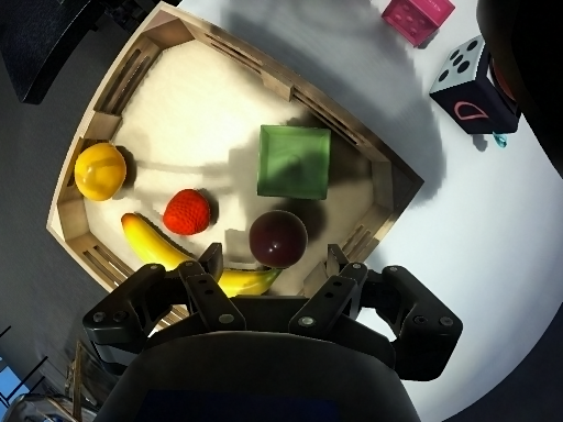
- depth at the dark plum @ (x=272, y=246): 20 centimetres
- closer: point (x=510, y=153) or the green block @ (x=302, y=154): the green block @ (x=302, y=154)
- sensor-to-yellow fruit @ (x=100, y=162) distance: 19 centimetres
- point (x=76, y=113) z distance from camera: 90 centimetres
